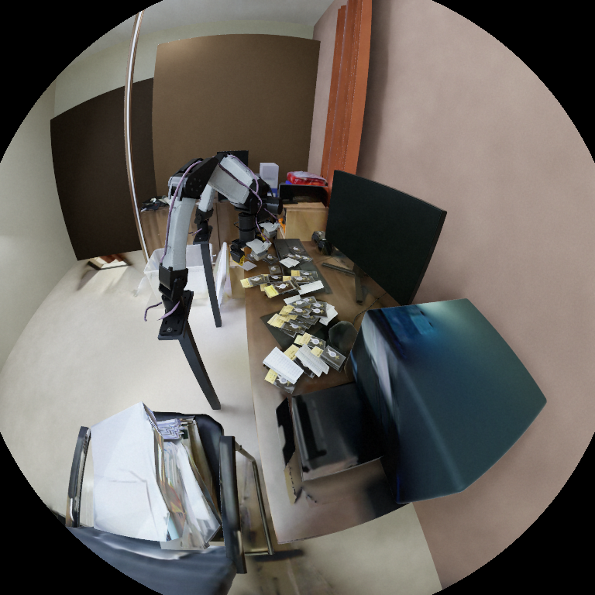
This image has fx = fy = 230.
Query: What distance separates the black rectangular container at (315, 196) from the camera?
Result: 1.335 m
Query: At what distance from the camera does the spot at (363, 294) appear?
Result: 0.787 m
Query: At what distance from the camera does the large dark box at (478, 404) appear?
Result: 0.243 m
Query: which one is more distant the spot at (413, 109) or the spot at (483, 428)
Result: the spot at (413, 109)
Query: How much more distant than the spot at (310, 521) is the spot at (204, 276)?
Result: 1.340 m
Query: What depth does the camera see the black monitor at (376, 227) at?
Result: 0.637 m
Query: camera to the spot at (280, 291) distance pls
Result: 0.701 m
